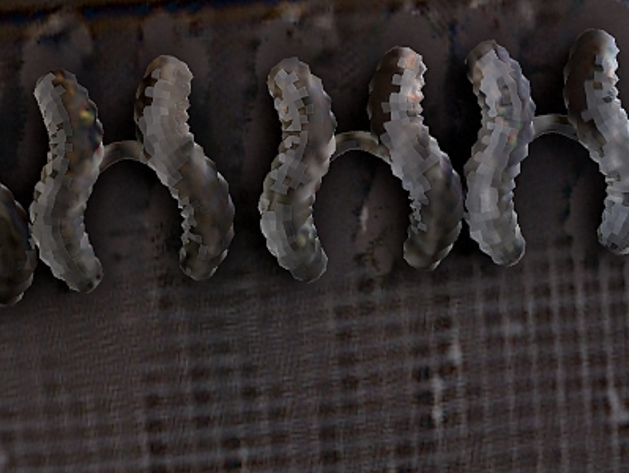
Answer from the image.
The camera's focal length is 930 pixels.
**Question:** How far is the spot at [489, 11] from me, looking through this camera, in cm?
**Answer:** about 23.6 cm

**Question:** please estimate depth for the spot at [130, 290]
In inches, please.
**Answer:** about 9.2 in

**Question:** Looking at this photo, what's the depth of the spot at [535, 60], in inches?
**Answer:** about 9.4 in

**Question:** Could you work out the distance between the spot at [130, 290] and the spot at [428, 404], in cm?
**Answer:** about 8.2 cm

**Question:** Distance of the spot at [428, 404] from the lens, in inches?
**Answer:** about 9.5 in

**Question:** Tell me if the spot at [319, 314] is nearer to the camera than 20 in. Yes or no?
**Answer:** yes

